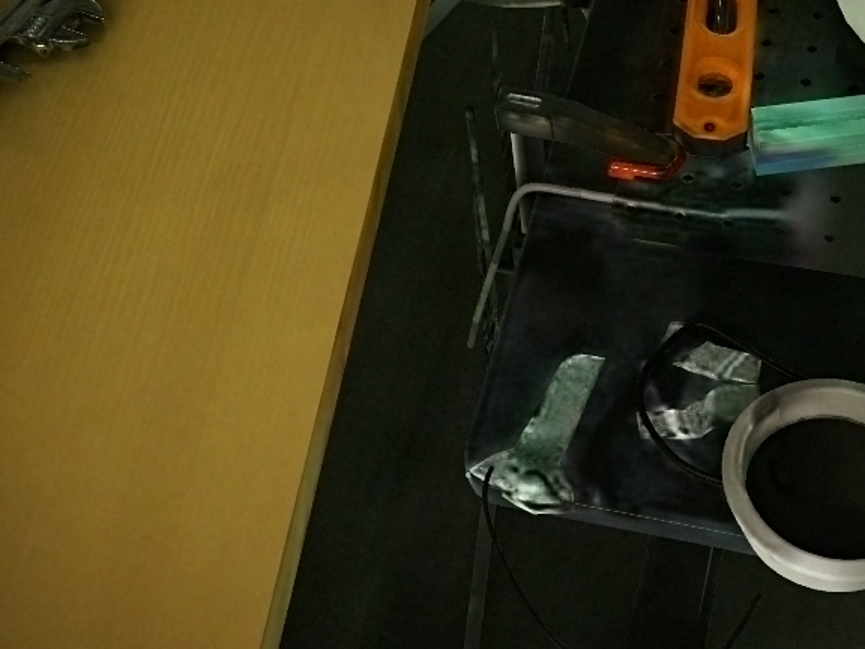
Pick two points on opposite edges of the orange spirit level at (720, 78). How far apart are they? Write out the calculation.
Real size ≈ 3.9 cm
Endpoints: (678, 75), (752, 81)
Size in the image = √((752 − 678)² + (81 − 75)²) = 74 px
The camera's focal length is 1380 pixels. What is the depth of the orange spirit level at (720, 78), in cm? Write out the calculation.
Distance = focal length × real size ÷ size in the image = 1380 × 3.9 ÷ 74 = 72.7 cm
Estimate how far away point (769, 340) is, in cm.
68.3
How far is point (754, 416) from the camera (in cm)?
62.6
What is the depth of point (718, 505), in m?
0.638
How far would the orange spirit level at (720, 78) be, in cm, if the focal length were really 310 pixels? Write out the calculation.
Distance = focal length × real size ÷ size in the image = 310 × 3.9 ÷ 74 = 16.3 cm
